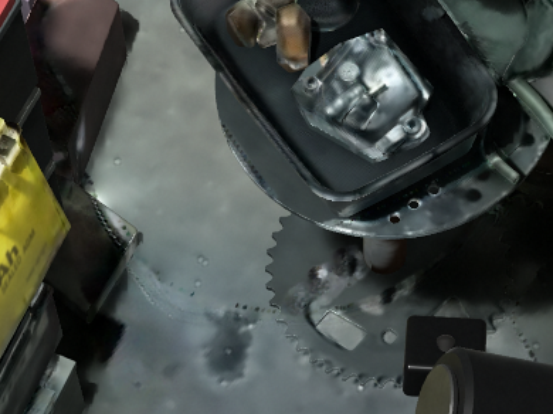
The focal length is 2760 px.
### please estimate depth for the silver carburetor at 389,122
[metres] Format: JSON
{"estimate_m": 1.50}

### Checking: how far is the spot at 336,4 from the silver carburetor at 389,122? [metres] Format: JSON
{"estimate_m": 0.09}

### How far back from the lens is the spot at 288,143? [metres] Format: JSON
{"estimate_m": 1.53}

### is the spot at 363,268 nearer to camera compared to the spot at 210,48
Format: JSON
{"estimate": false}

